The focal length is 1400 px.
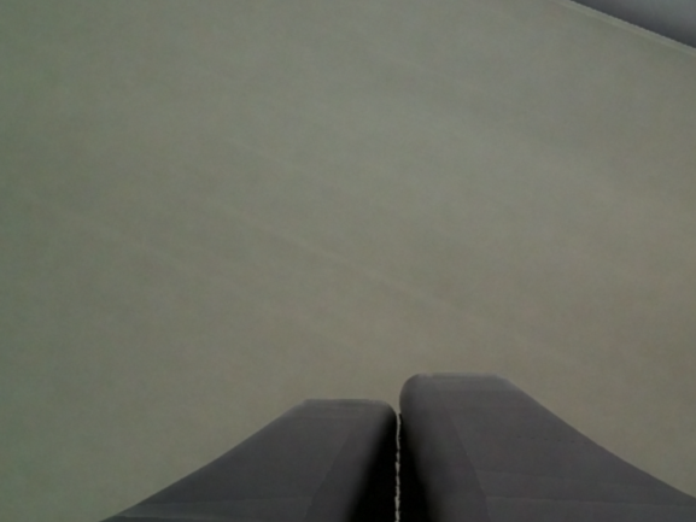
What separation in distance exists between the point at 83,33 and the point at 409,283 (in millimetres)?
75

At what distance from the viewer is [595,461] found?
0.063 meters

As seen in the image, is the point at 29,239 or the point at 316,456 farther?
the point at 29,239

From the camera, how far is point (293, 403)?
0.174 meters

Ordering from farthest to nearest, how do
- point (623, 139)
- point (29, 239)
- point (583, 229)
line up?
point (623, 139)
point (583, 229)
point (29, 239)

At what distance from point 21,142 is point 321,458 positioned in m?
0.144

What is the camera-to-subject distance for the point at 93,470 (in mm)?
161

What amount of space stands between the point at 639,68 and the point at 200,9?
0.079 metres

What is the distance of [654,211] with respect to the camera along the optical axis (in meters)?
0.218

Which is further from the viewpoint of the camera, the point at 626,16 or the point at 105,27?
the point at 626,16

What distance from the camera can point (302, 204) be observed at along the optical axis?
8.08 inches

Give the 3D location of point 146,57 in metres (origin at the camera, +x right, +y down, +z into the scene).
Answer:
(-0.032, -0.033, 0.229)

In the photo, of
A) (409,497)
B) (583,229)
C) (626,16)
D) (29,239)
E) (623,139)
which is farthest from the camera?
(626,16)

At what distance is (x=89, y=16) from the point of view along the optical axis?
9.29 inches

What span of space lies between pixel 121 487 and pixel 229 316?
0.032 meters

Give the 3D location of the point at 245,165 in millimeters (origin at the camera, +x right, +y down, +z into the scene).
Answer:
(-15, -14, 210)

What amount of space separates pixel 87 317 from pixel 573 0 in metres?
0.134

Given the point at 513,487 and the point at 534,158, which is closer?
the point at 513,487

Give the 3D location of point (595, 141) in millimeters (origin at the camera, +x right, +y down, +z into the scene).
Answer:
(41, -20, 231)

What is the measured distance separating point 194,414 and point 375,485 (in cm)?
9.9

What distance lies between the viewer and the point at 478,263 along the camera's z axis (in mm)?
201

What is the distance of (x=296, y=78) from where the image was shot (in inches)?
9.10

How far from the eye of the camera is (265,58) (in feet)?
0.770
